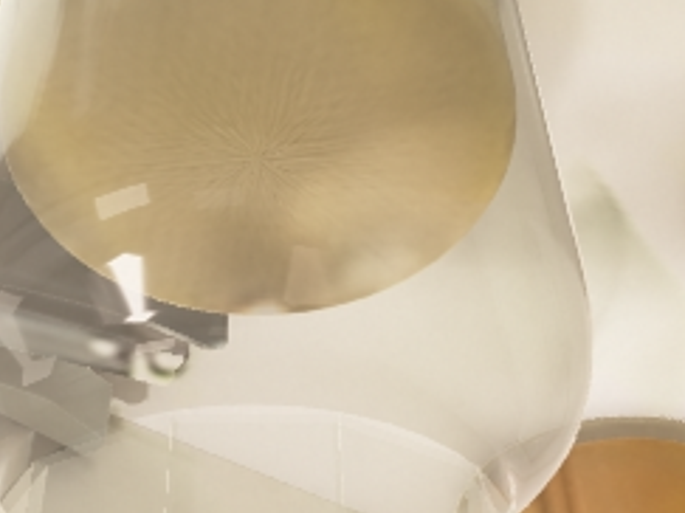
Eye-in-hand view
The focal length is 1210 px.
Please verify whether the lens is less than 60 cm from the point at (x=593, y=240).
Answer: yes
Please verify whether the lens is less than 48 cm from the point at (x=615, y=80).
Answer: yes
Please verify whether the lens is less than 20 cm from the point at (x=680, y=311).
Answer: no
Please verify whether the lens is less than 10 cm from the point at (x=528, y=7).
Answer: no
